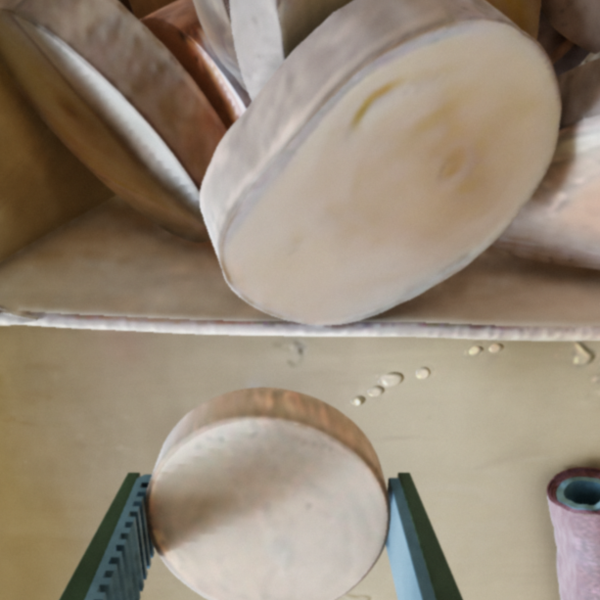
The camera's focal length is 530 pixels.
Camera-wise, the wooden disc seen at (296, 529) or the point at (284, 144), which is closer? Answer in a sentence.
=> Pretty sure it's the point at (284, 144).
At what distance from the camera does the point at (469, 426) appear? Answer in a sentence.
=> It's roughly 228 millimeters from the lens.
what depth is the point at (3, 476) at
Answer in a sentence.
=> I'd estimate 236 millimeters.
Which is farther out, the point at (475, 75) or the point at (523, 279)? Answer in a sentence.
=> I think the point at (523, 279).
